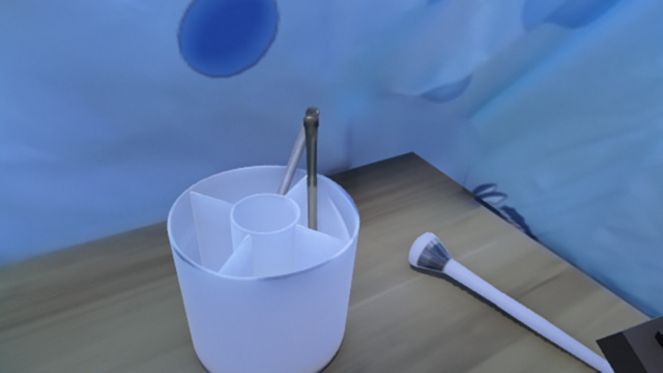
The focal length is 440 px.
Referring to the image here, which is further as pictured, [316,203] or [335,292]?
[316,203]

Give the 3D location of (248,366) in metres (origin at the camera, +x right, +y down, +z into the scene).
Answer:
(-0.052, 0.113, 0.278)

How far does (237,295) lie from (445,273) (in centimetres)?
20.9

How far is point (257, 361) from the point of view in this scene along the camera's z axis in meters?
0.275

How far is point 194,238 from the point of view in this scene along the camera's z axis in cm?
32.0

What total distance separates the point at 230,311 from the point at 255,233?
0.153 ft

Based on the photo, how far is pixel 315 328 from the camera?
276 mm

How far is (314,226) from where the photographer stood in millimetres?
327

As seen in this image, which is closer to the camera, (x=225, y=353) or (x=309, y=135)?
(x=225, y=353)

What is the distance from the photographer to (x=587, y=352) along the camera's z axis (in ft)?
1.062

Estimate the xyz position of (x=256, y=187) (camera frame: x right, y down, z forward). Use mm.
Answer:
(-58, 0, 342)

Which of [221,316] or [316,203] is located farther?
[316,203]

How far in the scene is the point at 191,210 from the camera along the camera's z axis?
0.310 m

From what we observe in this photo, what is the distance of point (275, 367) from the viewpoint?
0.920 feet

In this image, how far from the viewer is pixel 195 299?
0.261 m

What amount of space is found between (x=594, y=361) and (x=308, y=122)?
26.8 cm
